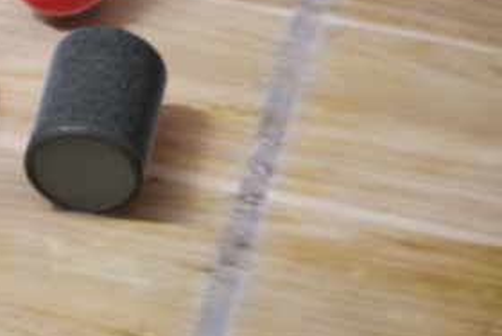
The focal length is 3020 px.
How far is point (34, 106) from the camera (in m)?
2.042
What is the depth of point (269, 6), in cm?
210.7
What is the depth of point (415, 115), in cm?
203.0
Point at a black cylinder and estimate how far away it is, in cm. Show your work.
Pixel: (97, 148)
Endpoints: (73, 211), (119, 28)
Span in the image = sqrt((119 - 73)**2 + (211 - 28)**2) = 189 px
Actual span ~ 12.3 cm
Distance = focal length * actual span / span in the image = 3020 * 12.3 / 189 = 196.5 cm
